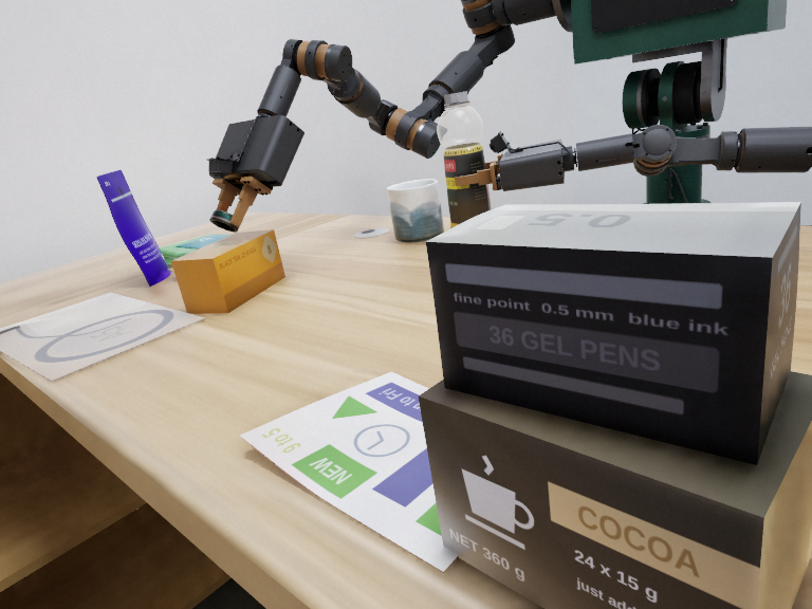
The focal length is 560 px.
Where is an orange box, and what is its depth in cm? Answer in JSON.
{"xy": [228, 269], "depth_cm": 76.5}
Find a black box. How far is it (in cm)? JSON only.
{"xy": [687, 315], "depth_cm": 19.0}
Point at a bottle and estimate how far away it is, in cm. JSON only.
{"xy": [464, 139], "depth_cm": 83.9}
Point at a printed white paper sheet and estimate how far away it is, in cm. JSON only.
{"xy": [372, 482], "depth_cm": 36.9}
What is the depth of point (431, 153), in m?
1.132
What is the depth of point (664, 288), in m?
0.192
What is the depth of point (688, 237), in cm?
19.9
